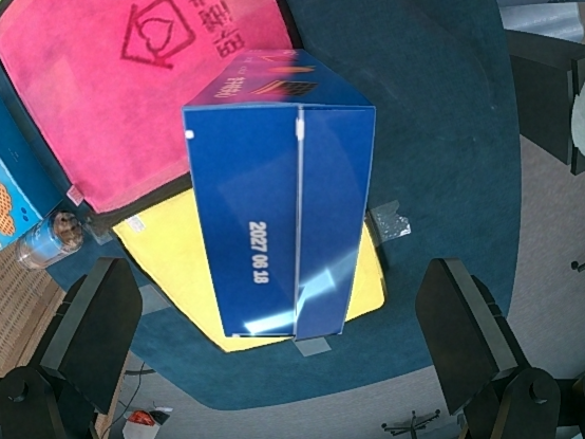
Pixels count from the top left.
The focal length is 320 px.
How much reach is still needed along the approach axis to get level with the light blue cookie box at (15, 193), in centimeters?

17.9 centimeters

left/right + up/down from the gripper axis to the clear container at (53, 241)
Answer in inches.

10.5 inches to the left; 5.5 inches down

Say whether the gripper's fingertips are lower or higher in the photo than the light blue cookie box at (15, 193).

lower

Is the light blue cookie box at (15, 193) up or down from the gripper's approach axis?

down

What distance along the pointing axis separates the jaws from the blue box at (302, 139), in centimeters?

1.4 centimeters

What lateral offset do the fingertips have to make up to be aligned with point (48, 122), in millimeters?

264 millimeters to the left

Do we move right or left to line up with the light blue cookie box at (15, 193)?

left

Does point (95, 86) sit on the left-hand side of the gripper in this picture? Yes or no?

yes

